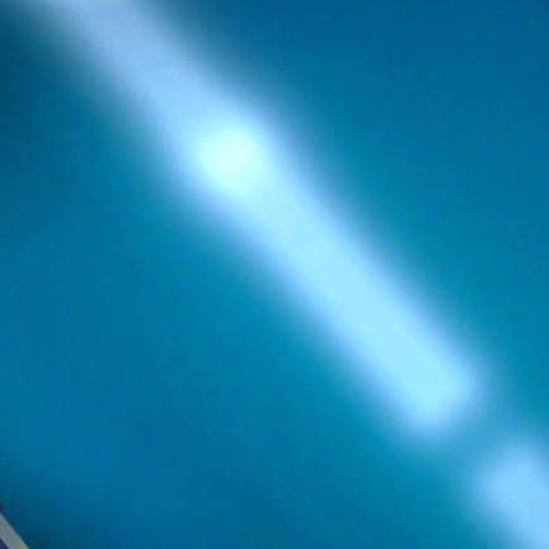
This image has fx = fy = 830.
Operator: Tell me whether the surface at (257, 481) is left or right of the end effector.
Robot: For the surface at (257, 481), it's left.
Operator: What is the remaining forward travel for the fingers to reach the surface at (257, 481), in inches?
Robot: 3.8 inches ahead.
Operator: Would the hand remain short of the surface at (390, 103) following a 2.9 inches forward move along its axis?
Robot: Yes
